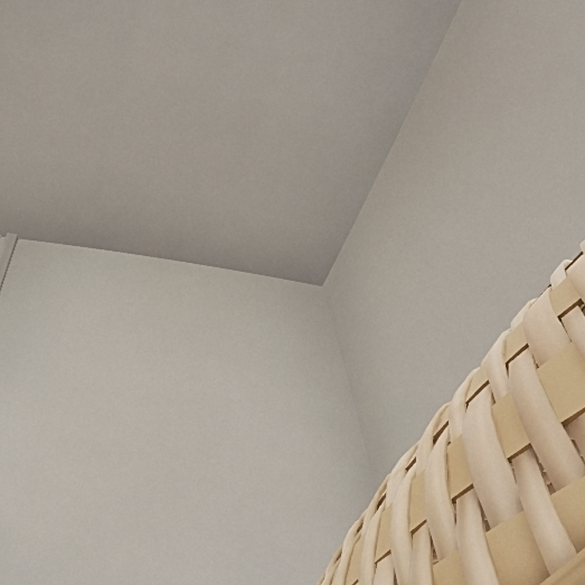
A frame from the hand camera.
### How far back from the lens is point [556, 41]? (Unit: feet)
~4.5 ft.

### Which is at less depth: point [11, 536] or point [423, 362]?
Point [11, 536].

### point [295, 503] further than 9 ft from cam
No.

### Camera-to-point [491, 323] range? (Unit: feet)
~5.0 ft.

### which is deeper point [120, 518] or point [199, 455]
Point [199, 455].

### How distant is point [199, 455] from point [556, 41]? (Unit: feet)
~5.8 ft.

